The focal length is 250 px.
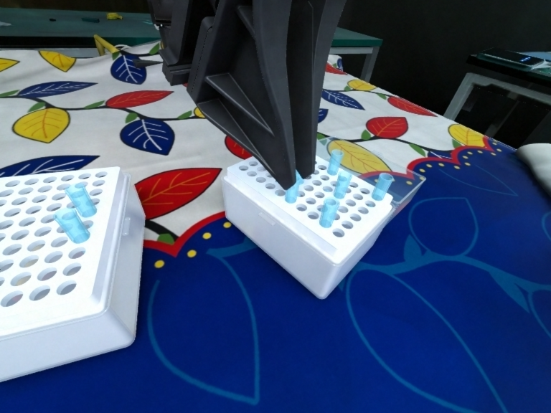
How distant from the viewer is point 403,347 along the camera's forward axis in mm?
167

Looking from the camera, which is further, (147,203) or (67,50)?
(67,50)

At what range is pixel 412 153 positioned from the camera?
0.368 meters

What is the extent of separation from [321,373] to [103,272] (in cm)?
14.1

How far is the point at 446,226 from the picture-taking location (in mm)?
258

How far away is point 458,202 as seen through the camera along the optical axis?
290 millimetres

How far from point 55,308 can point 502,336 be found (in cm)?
27.7

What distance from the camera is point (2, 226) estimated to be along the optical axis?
145 mm

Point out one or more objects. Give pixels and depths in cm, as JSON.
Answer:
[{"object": "handset", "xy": [507, 56], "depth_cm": 92.5}]

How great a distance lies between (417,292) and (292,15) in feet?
0.697

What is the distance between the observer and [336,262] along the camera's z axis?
0.153m

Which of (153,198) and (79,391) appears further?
(153,198)

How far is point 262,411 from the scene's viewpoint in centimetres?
13.6

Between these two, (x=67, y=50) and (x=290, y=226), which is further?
(x=67, y=50)

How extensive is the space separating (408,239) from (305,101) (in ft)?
0.573

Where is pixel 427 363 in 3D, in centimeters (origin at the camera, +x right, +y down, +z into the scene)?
(10.0, 10.3, 16.1)

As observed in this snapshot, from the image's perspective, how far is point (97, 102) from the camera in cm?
41.4

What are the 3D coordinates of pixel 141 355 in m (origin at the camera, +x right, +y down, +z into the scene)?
(-0.082, 0.092, 0.151)
